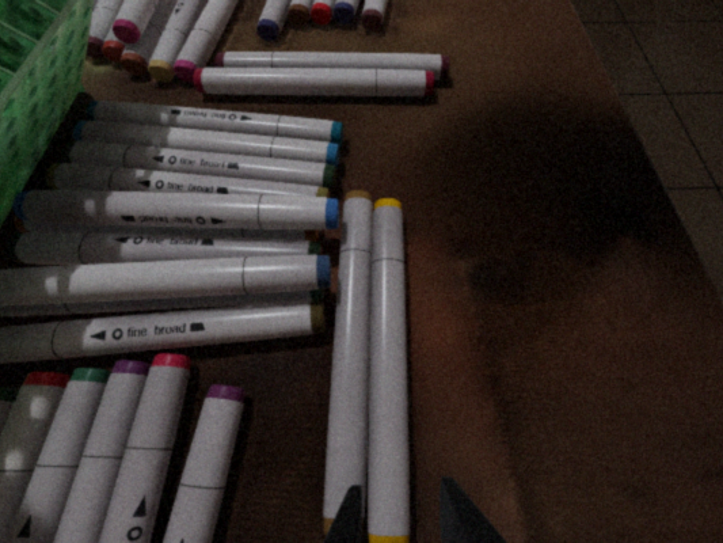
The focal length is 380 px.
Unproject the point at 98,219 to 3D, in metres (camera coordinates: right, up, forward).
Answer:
(-0.122, 0.024, 0.179)

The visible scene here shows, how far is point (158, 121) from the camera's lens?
22.3cm

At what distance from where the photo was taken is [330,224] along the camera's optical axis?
17.8 centimetres

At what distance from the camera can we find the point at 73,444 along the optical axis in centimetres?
14.8

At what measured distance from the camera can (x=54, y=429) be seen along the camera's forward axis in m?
0.149

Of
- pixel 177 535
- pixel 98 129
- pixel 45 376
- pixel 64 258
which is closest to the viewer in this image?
pixel 177 535

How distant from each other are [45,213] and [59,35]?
0.255 ft

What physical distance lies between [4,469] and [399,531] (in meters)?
0.146

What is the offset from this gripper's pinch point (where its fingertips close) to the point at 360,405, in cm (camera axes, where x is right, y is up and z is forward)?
(-1.2, 1.0, 4.5)

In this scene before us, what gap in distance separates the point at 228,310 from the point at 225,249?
0.031 metres

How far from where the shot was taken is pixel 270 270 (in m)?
0.162

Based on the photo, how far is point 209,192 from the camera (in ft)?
0.651

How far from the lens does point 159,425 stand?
150 millimetres

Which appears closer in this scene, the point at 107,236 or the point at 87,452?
the point at 87,452

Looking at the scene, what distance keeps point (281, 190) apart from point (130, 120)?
10.7 centimetres

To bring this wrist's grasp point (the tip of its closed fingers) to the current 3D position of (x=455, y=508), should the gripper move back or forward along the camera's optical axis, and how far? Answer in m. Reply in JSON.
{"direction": "back", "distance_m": 0.020}

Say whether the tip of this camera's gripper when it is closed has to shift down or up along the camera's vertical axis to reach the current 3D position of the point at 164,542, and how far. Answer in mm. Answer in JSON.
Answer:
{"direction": "down", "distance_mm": 31}

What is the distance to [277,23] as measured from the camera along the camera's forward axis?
26.4 cm

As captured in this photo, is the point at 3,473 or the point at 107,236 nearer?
the point at 3,473

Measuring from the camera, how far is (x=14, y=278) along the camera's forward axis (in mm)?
161

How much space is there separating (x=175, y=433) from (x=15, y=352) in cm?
7.8

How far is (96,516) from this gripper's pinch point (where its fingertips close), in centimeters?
11.2

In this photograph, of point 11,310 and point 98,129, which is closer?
point 11,310

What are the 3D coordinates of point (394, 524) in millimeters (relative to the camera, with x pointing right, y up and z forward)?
(11, -89, 133)

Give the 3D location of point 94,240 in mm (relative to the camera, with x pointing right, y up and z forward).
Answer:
(-128, 15, 185)

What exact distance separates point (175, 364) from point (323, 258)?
0.076 metres

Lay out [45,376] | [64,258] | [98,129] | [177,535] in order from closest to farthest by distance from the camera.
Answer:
[177,535] < [45,376] < [64,258] < [98,129]
